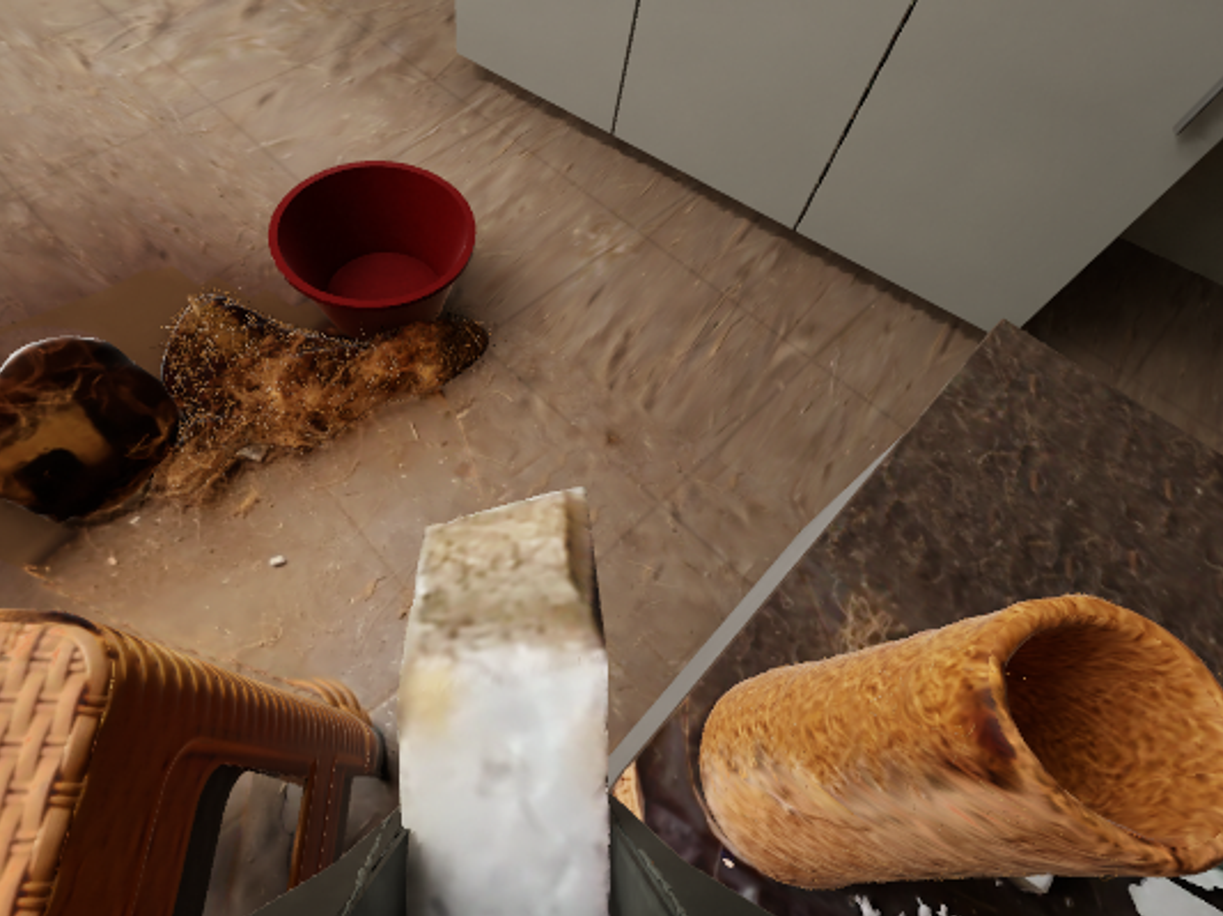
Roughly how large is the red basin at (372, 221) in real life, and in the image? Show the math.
Physical span ≈ 29.5 cm
Opposite edges: (307, 177), (444, 301)
Apparent span = √((444 − 307)² + (301 − 177)²) = 185 px
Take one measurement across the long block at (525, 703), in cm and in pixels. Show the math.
Physical span ≈ 3.4 cm
Opposite edges: (397, 705), (607, 702)
Apparent span = √((607 − 397)² + (705 − 702)²) = 210 px
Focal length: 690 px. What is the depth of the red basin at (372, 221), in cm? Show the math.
Distance from the camera = focal length × physical span ÷ apparent span = 690 × 29.5 ÷ 185 = 110.0 cm
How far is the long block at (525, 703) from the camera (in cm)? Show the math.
Distance from the camera = focal length × physical span ÷ apparent span = 690 × 3.4 ÷ 210 = 11.2 cm
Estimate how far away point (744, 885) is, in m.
0.394
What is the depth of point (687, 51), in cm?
114.2
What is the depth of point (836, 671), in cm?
30.1
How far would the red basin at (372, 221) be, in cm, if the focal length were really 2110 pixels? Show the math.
Distance from the camera = focal length × physical span ÷ apparent span = 2110 × 29.5 ÷ 185 = 336.5 cm
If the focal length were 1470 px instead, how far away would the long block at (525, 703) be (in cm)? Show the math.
Distance from the camera = focal length × physical span ÷ apparent span = 1470 × 3.4 ÷ 210 = 23.8 cm
